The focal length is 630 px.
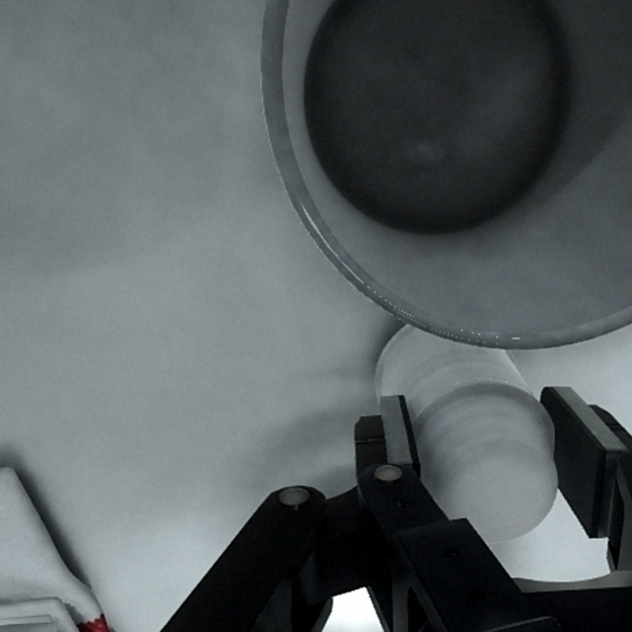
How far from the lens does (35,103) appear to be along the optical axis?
18.4 centimetres

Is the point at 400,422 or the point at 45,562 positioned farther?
the point at 45,562

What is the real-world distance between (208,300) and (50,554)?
0.105 m

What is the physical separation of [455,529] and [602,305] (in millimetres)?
45

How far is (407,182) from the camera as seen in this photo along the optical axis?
182 mm

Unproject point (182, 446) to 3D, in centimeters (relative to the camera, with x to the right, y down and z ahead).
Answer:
(-4.5, 4.5, 21.6)

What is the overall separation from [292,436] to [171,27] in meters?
0.127

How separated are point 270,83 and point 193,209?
0.105 m

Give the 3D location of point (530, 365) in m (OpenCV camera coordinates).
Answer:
(0.071, 0.016, 0.205)

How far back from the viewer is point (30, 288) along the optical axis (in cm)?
20.0

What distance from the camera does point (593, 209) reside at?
0.452ft

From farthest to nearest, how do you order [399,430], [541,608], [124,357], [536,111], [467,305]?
[124,357] → [536,111] → [399,430] → [467,305] → [541,608]

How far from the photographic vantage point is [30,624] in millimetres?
224

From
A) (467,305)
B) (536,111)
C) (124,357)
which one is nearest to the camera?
(467,305)

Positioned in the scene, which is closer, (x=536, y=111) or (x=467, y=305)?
(x=467, y=305)

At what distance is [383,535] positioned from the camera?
0.343 ft

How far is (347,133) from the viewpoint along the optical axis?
178 mm

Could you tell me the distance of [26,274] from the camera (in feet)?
0.651

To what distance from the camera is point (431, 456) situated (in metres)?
0.144

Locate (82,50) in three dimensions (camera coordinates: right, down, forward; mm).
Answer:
(-62, -71, 179)

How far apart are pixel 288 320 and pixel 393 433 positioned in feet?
0.229

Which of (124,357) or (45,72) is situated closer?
(45,72)

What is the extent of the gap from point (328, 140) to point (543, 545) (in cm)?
16.4
